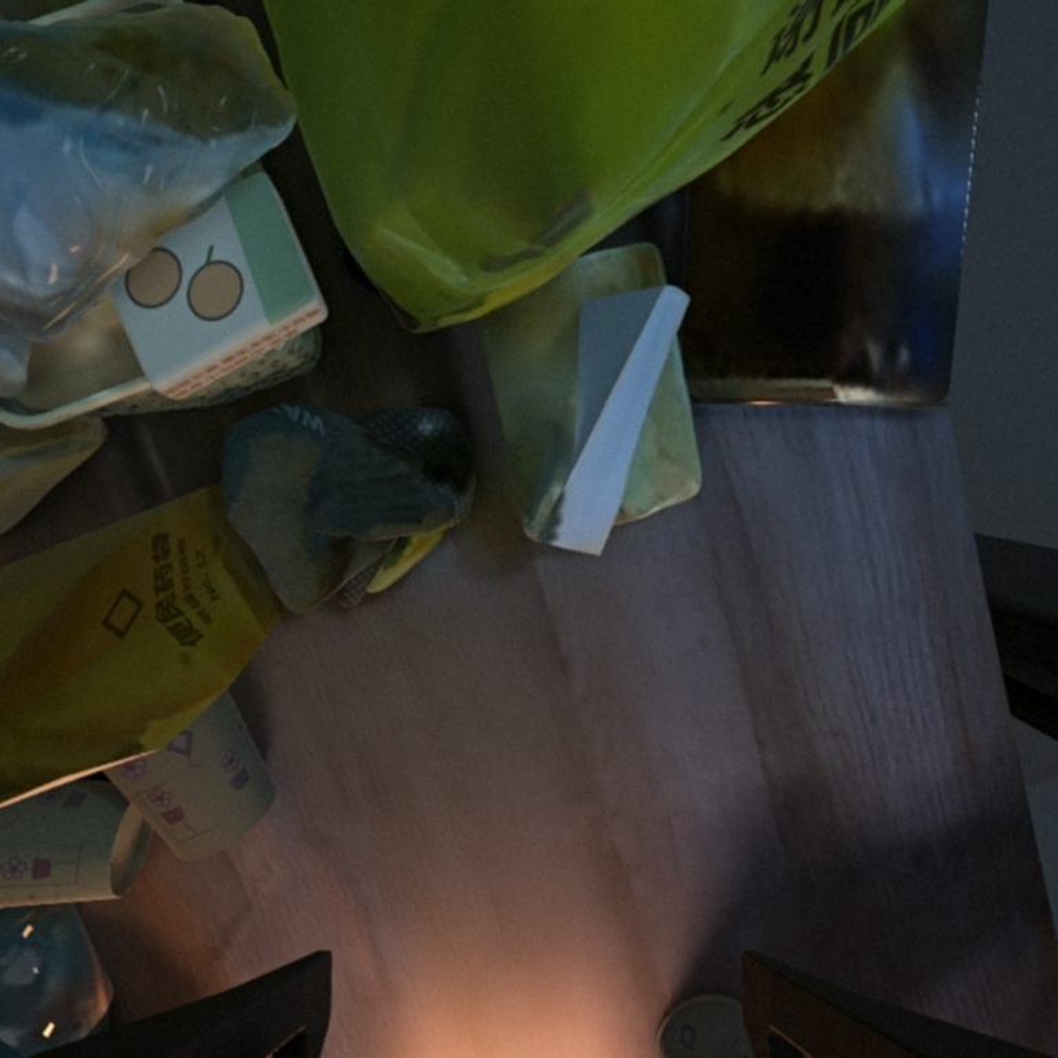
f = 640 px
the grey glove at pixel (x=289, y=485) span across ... 8.6 cm
